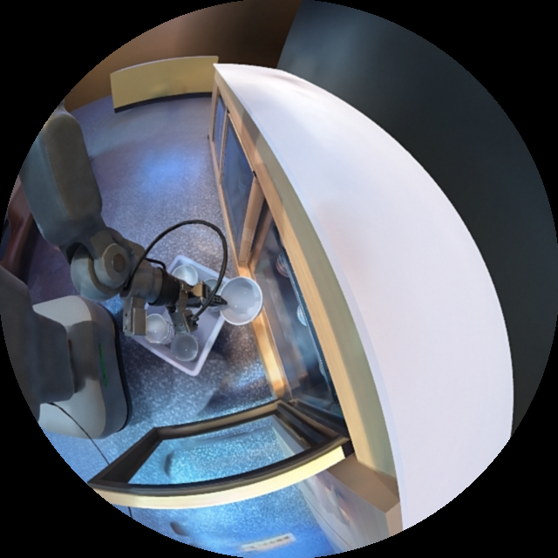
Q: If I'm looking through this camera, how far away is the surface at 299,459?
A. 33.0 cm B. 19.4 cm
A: B
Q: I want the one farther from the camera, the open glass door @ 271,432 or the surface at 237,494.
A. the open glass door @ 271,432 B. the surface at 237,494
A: A
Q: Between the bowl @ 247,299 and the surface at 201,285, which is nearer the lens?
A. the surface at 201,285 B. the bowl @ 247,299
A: A
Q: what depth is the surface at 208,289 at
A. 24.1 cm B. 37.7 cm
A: B
